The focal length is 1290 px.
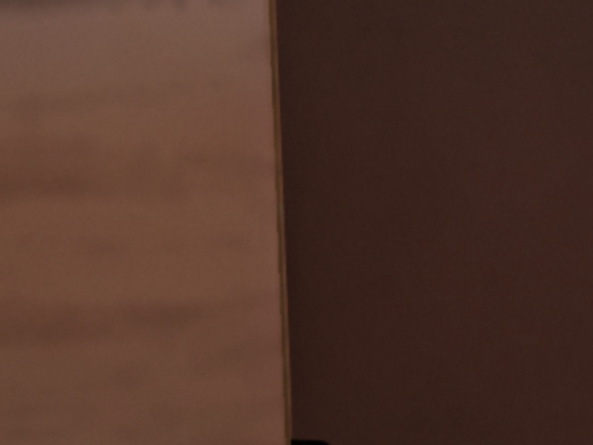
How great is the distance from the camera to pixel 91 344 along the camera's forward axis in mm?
117

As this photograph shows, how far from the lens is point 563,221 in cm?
32.9

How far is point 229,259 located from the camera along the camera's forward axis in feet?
0.385

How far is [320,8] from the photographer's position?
13.11 inches

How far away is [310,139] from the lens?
0.330 metres

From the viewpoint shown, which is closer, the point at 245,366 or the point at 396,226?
the point at 245,366

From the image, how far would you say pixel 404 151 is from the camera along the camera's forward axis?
13.00 inches

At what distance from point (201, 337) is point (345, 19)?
22.6 centimetres

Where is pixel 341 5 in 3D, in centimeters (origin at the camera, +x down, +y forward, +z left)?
(-5.6, 33.3, -1.1)

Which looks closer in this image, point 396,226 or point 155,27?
point 155,27

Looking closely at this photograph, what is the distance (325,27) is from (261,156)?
21.9 centimetres

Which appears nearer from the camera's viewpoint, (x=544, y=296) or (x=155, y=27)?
(x=155, y=27)

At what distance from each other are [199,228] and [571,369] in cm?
22.5

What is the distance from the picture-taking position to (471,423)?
0.325 metres

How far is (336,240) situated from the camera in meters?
0.328

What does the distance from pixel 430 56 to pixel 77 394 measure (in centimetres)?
23.0

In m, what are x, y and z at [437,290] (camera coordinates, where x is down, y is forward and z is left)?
(0.017, 0.327, -0.036)

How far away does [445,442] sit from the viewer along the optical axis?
32.4cm

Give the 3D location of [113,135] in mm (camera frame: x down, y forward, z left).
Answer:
(-8, 118, 17)

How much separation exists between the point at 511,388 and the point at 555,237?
4.0cm
